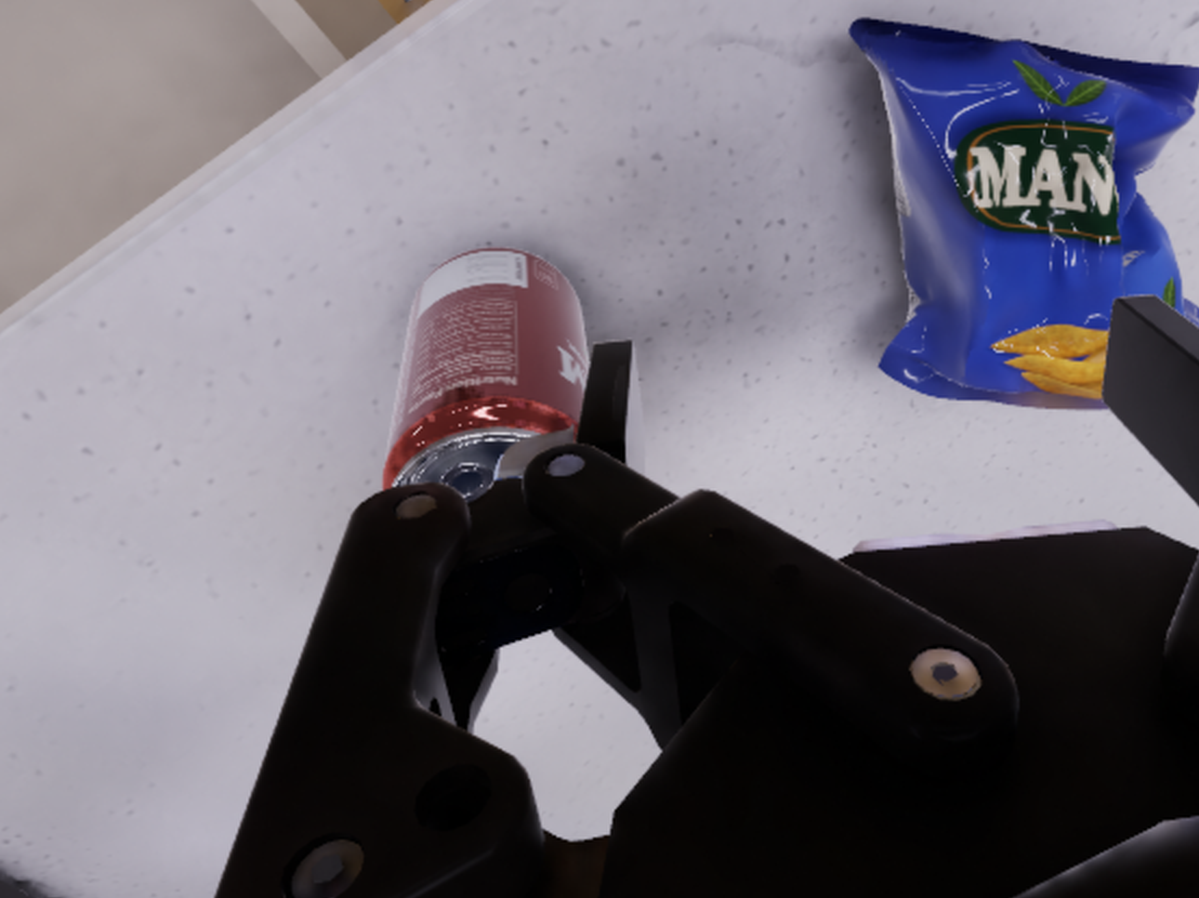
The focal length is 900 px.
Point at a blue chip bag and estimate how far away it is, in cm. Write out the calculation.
Pixel: (983, 156)
Edges: (1025, 41), (1037, 408)
Size in the image = √((1037 - 1025)² + (408 - 41)²) = 367 px
Actual size ≈ 11.6 cm
Depth = focal length × actual size / size in the image = 900 × 11.6 / 367 = 28.4 cm
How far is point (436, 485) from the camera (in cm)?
11.3
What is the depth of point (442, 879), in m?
0.066
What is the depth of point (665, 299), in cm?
32.7
